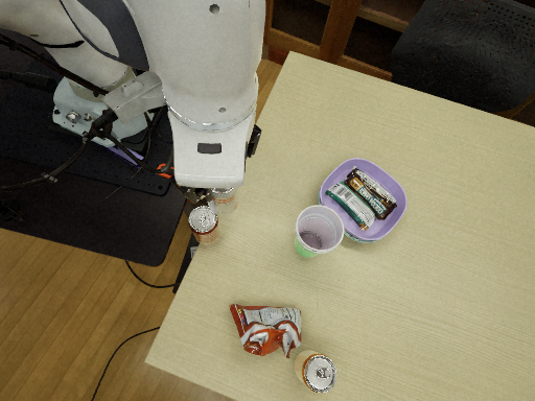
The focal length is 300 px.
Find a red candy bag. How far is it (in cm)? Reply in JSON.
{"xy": [259, 333], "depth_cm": 51.5}
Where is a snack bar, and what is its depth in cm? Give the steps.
Position in the image: (366, 193)
Edge pixels: (349, 177), (386, 217)
Size in pixels = √((386 − 349)² + (217 − 177)²) = 54 px
Physical size ≈ 12.5 cm
Distance from the camera = focal length × physical size ÷ size in pixels = 300 × 12.5 ÷ 54 = 69.4 cm
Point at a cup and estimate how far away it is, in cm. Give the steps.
Position in the image: (322, 233)
Edge pixels: (295, 228), (343, 228)
Size in pixels = 343 − 295 = 48 px
Physical size ≈ 9.7 cm
Distance from the camera = focal length × physical size ÷ size in pixels = 300 × 9.7 ÷ 48 = 60.6 cm
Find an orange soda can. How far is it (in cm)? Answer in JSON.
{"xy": [313, 374], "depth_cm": 48.7}
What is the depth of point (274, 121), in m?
0.812
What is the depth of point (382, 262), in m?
0.676
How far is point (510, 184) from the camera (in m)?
0.786
